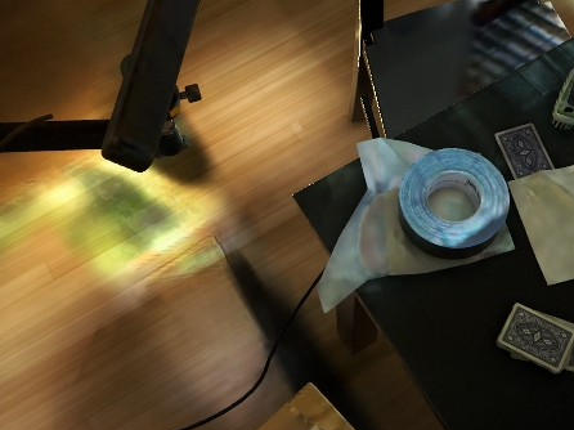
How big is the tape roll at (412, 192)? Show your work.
Physical span ≈ 16.1 cm
Edge pixels: (453, 148), (453, 259)
Apparent span = 259 − 148 = 111 px
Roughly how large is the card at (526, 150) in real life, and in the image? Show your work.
Physical span ≈ 6.4 cm
Edge pixels: (505, 160), (542, 143)
Apparent span = √((542 − 505)² + (160 − 143)²) = 41 px
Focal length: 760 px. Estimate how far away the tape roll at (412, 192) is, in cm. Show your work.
Depth = focal length × physical span / apparent span = 760 × 16.1 / 111 = 110.2 cm
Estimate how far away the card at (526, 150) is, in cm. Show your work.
Depth = focal length × physical span / apparent span = 760 × 6.4 / 41 = 118.6 cm
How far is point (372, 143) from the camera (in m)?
1.131
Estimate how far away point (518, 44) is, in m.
1.553
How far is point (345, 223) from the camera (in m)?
1.101
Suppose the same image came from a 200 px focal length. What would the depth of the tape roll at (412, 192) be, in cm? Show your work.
Depth = focal length × physical span / apparent span = 200 × 16.1 / 111 = 29.0 cm
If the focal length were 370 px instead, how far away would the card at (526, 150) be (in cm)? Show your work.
Depth = focal length × physical span / apparent span = 370 × 6.4 / 41 = 57.8 cm
